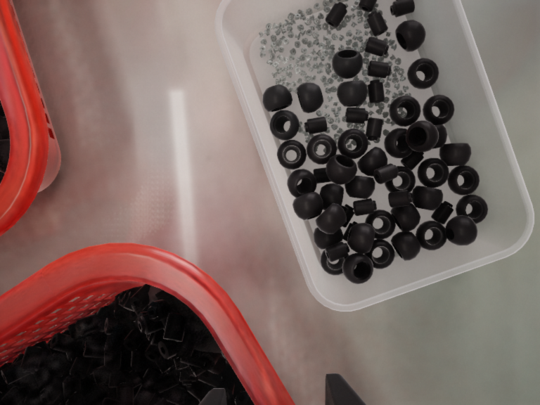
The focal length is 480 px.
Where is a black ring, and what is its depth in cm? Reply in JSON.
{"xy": [432, 71], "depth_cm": 28.1}
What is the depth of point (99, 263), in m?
0.204
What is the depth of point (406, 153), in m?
0.281
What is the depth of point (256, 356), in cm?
20.3
